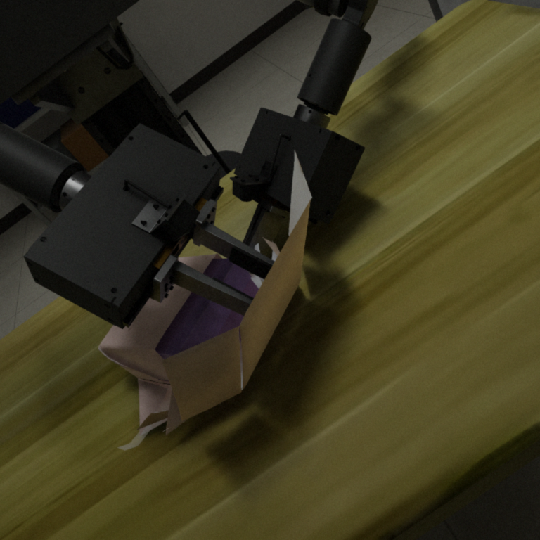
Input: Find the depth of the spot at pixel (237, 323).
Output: approx. 0.571 metres
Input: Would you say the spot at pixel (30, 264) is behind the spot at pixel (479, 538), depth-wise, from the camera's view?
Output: no
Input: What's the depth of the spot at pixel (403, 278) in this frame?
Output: approx. 0.522 metres
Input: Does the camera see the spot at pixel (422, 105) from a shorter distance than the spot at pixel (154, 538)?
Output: no
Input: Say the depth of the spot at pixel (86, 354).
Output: approx. 0.719 metres
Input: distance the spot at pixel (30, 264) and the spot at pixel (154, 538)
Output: approx. 0.242 metres
